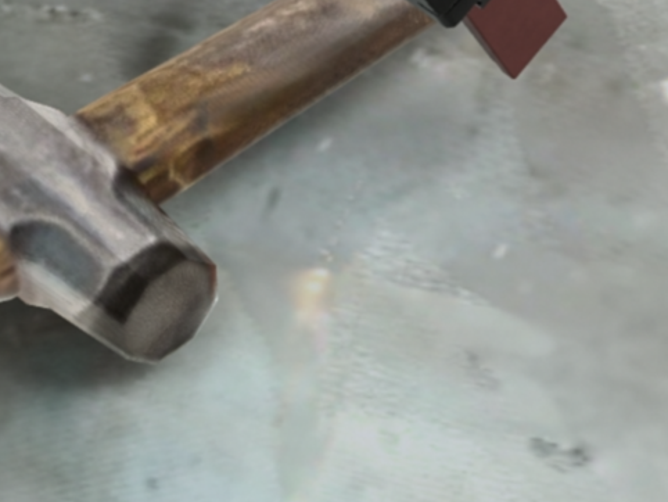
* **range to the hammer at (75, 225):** 20.9 inches.
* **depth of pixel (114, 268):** 20.7 inches.
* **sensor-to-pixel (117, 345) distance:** 20.9 inches.
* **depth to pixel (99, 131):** 21.8 inches.
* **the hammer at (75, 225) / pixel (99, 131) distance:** 1.2 inches.
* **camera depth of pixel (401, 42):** 23.4 inches.
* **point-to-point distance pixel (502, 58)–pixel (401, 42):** 1.2 inches.
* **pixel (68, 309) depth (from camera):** 21.1 inches.
